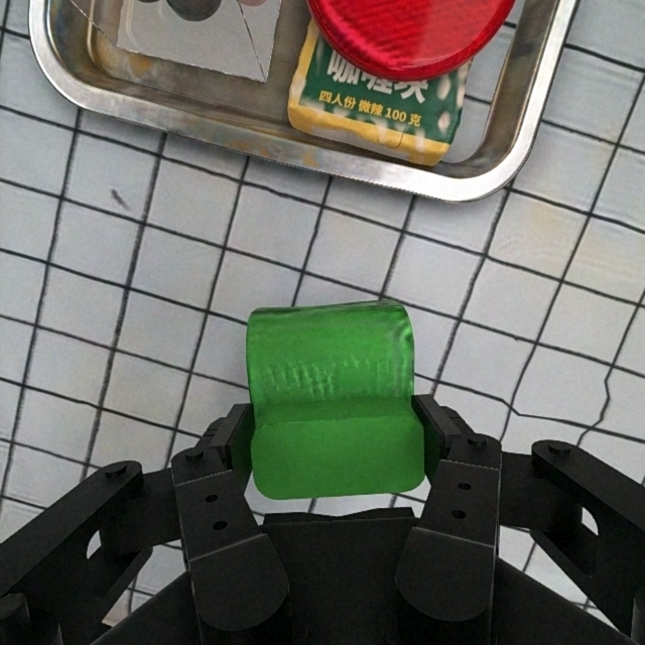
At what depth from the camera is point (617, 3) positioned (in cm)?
19.9

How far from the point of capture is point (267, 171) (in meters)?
0.214

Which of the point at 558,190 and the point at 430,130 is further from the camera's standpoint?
the point at 558,190

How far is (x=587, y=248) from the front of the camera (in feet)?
0.713

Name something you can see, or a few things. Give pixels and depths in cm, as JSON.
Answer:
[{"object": "yellow curry box", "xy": [428, 110], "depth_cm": 18.4}, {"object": "green toy block", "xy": [344, 377], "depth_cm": 14.6}, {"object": "silver metal tray", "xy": [206, 109], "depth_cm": 20.4}]

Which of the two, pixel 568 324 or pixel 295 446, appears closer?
pixel 295 446

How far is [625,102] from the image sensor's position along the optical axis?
0.206 meters

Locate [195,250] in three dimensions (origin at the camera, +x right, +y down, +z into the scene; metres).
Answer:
(-0.073, -0.041, 0.221)

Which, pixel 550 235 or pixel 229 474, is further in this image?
pixel 550 235

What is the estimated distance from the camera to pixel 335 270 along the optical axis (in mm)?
222

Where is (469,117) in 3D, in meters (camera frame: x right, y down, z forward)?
(0.079, -0.110, 0.208)

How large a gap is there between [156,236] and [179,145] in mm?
51

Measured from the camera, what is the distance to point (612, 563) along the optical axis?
7.6cm

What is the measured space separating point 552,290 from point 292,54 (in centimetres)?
19.2

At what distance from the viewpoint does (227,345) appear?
22.9cm

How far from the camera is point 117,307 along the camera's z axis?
0.743 feet

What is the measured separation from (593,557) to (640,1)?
0.870 ft

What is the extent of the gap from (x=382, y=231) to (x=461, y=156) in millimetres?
57
